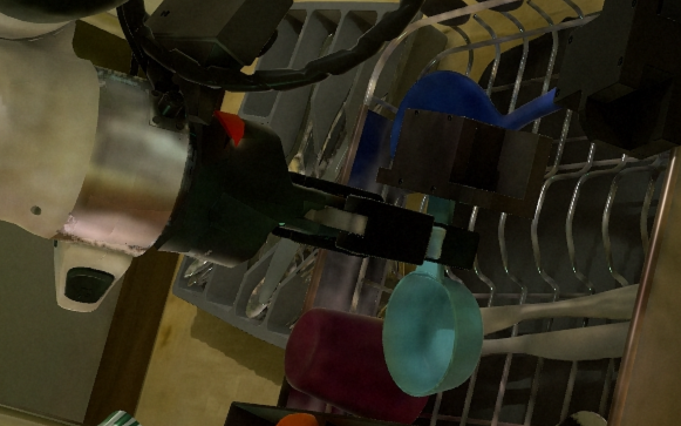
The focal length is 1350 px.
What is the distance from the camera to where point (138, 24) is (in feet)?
2.243

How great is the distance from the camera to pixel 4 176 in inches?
23.70

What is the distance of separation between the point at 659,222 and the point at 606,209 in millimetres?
94

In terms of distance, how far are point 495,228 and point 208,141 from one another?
38.5 cm

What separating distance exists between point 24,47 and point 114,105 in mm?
50

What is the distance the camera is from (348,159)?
0.981 meters

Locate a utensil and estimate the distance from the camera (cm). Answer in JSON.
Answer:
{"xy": [612, 306], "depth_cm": 80.6}

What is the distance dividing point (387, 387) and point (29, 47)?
38.1 centimetres

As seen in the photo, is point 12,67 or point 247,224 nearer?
point 12,67

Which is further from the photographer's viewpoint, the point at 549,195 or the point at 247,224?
the point at 549,195

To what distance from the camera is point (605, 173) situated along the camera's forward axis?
0.844 metres

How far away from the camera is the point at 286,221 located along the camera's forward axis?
0.667 metres

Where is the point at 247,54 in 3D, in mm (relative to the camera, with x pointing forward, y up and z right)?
(625, 73, -43)

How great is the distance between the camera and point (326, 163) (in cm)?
122.9

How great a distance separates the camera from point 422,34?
1.131m

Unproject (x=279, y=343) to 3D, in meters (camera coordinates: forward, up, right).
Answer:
(1.125, -0.109, -0.051)

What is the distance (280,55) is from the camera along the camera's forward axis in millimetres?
1338
